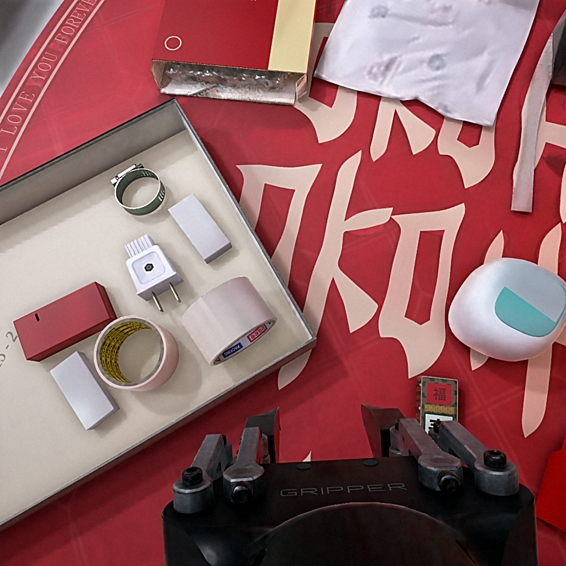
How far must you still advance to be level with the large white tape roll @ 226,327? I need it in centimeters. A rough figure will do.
Estimated 3 centimeters.
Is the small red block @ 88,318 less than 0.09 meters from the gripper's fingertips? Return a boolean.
False
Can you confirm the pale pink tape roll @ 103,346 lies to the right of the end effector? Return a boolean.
False
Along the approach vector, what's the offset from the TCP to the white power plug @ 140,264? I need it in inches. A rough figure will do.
3 inches.
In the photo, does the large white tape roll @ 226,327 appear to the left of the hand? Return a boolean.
True
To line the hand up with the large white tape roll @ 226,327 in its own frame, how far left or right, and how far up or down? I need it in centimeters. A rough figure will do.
You'd move 5 centimeters left and 4 centimeters up.
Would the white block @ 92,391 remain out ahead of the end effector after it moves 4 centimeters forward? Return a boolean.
True
